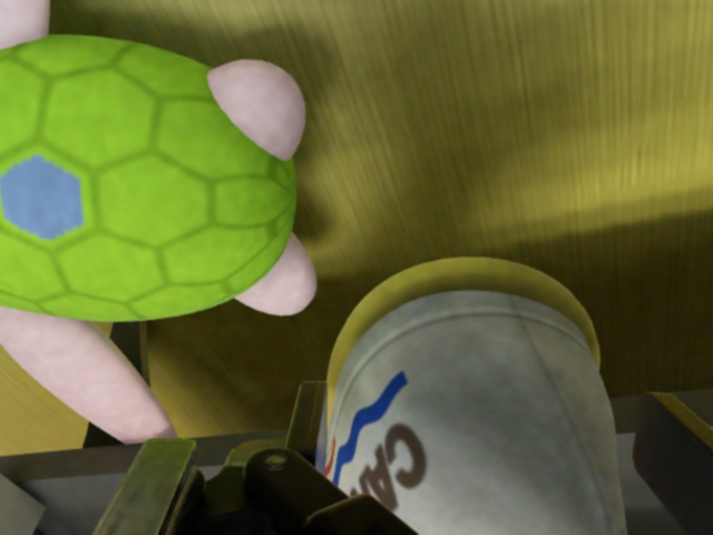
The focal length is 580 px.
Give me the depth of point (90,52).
19.1 centimeters
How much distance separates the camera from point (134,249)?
19.1 centimeters
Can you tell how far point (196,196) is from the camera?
18.9 centimeters
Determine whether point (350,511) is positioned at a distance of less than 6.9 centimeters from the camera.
No
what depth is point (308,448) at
11.8 centimeters
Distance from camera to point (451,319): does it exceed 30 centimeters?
No
